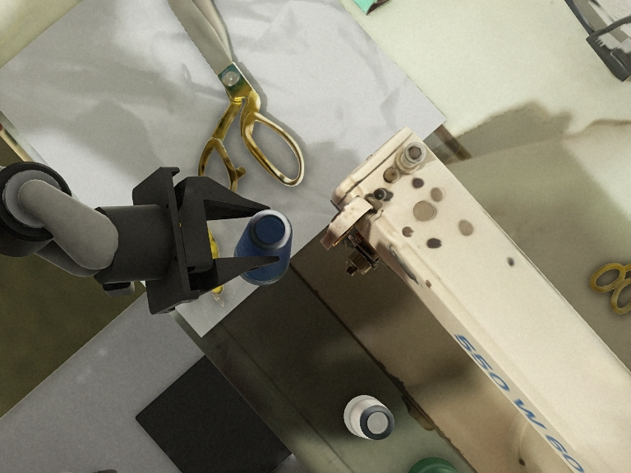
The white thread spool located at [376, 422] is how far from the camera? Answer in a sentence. Along the camera's viewing axis, the white thread spool located at [376, 422] is 84.2 cm out.
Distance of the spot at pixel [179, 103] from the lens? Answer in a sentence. The distance between the lens and the spot at pixel [179, 103] is 95.7 cm.
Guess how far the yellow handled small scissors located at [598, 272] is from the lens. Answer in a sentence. Judging by eye, the yellow handled small scissors located at [598, 272] are 95.1 cm from the camera.
